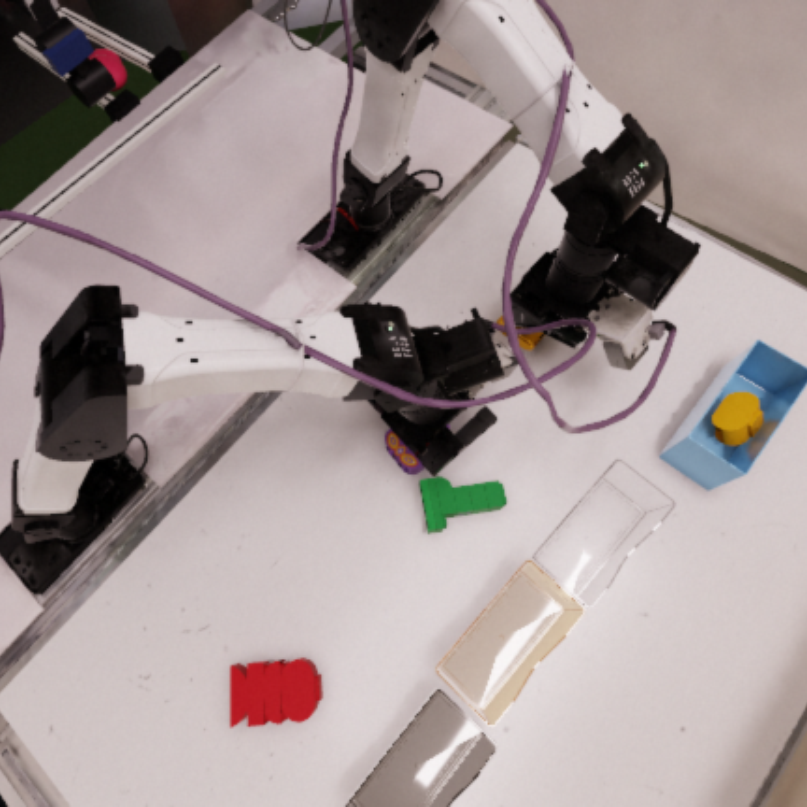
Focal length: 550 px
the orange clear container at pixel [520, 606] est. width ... 87 millimetres
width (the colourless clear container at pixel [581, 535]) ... 86 millimetres
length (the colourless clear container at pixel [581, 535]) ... 163 millimetres
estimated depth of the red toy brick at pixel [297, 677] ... 633 millimetres
